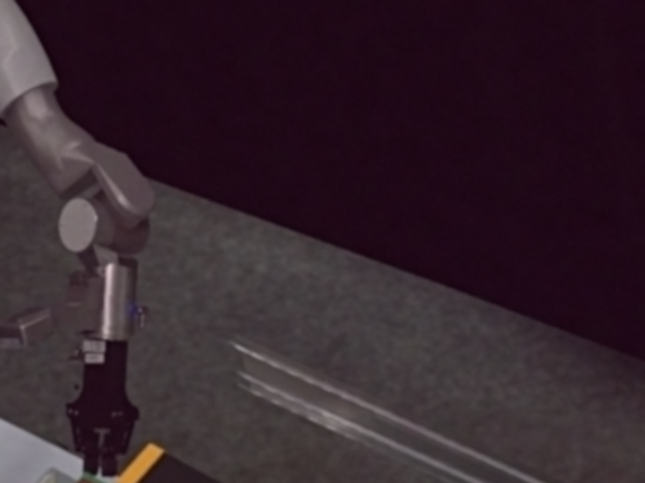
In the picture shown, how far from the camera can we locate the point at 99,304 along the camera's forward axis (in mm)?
4415

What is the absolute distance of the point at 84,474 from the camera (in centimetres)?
434.3

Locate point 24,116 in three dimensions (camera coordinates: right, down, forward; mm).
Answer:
(-325, -137, 4470)

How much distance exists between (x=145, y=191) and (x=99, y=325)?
0.503 ft

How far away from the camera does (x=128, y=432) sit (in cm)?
442.3

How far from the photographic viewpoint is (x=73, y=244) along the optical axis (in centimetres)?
443.0

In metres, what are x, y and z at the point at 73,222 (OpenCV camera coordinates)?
(-0.269, -0.021, 4.432)

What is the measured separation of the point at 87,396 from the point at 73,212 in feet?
0.659

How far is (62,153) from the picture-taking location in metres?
4.446

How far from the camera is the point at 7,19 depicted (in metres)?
4.476

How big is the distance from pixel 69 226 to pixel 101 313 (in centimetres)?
10.1

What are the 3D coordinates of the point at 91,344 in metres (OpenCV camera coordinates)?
(-0.250, 0.112, 4.439)

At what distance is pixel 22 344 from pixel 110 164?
234 mm

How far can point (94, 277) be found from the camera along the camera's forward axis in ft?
14.502

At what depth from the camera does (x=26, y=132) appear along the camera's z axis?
4.468 m

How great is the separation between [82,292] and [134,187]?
0.418ft

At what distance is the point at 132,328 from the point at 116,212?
12.8cm

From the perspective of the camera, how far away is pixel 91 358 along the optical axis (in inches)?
174.69
